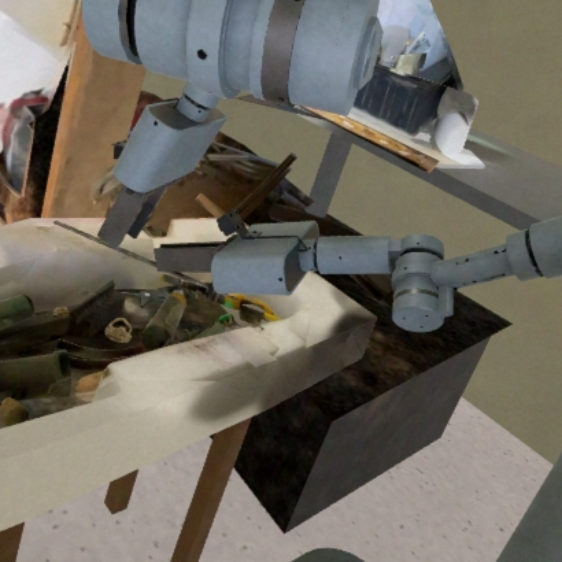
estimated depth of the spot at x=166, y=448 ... 0.787 m
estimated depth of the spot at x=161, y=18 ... 0.289 m
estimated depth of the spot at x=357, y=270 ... 0.700 m
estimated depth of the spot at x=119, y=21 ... 0.299 m
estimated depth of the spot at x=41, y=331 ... 0.826 m
